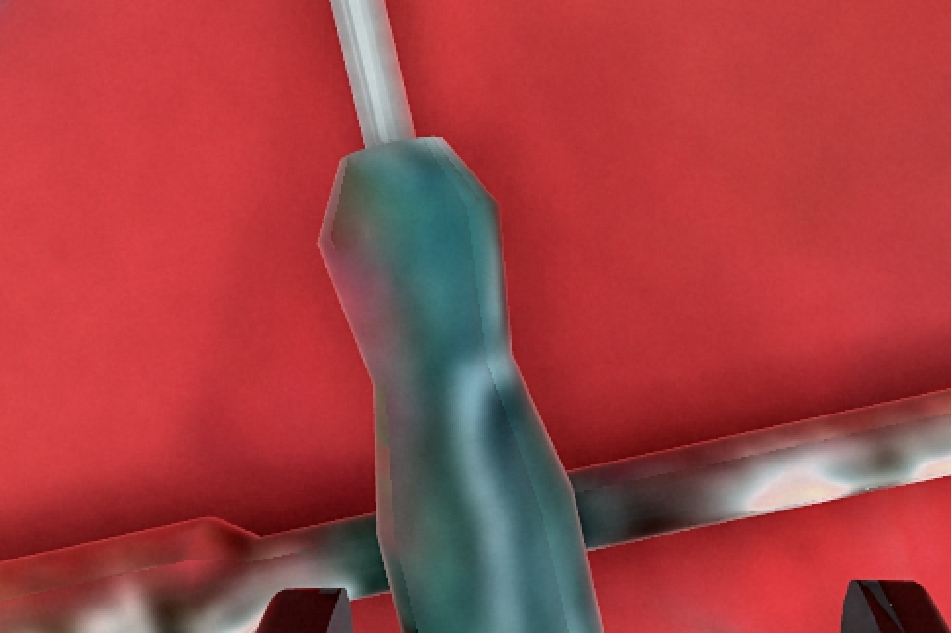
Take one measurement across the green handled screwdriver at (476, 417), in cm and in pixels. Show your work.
True size: about 2.2 cm
Edge pixels: (374, 440), (535, 404)
Apparent size = sqrt((535 - 374)^2 + (440 - 404)^2) = 165 px
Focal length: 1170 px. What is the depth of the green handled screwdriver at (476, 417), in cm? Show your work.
Distance from the camera = focal length * true size / apparent size = 1170 * 2.2 / 165 = 15.6 cm
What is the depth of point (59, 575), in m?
0.183
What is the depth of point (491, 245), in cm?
15.4
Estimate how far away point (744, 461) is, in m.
0.176
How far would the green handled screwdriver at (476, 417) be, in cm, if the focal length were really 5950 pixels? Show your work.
Distance from the camera = focal length * true size / apparent size = 5950 * 2.2 / 165 = 79.3 cm
